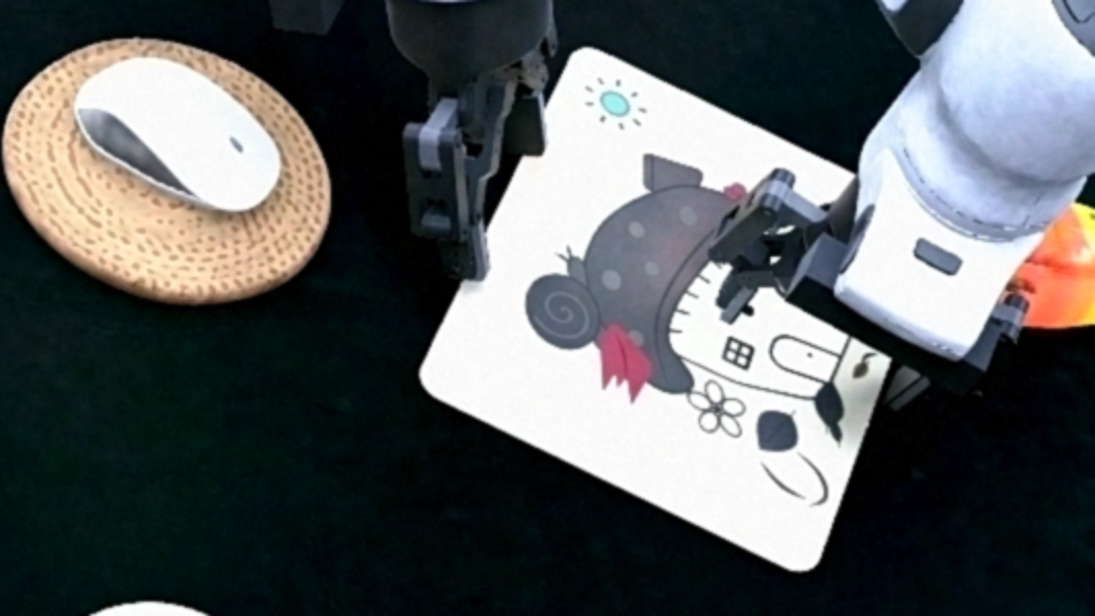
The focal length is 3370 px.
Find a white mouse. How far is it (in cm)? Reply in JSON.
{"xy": [216, 138], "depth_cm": 156.3}
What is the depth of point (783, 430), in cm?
161.0
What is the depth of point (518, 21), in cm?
151.0
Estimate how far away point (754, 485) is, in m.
1.584
